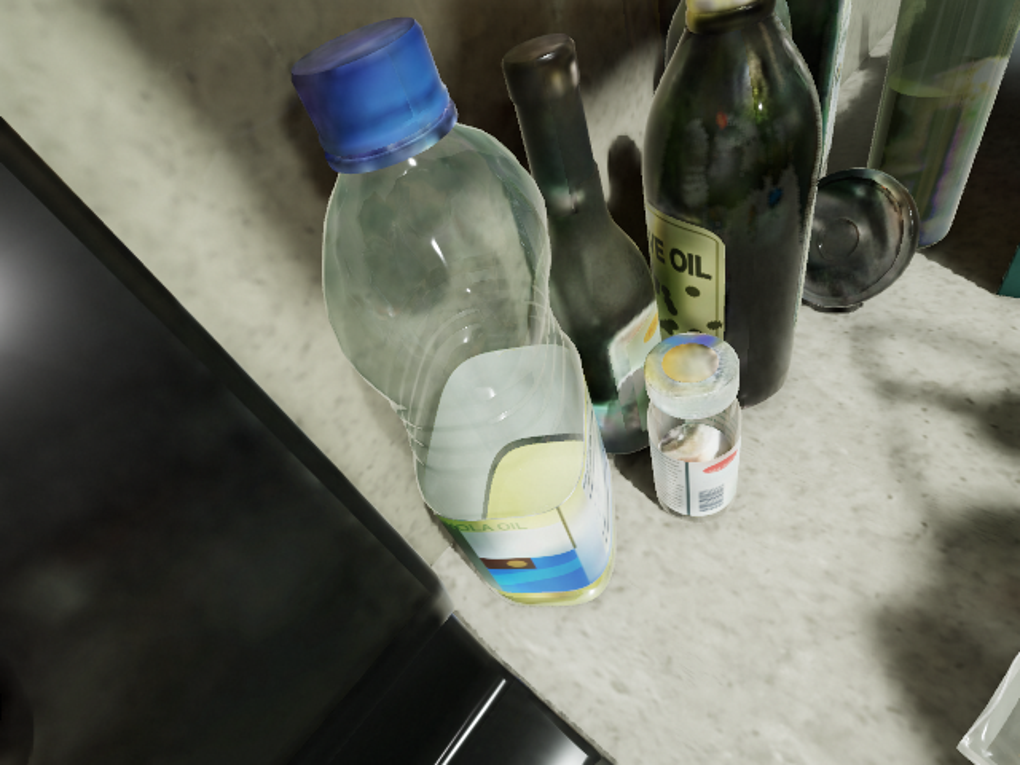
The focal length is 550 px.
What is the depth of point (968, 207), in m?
0.43
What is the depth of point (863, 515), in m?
0.30
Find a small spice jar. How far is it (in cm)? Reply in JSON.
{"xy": [690, 447], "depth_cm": 26.2}
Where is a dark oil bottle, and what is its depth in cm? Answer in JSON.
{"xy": [705, 206], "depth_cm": 25.4}
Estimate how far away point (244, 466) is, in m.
0.09
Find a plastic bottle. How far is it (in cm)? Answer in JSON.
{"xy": [475, 396], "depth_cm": 18.5}
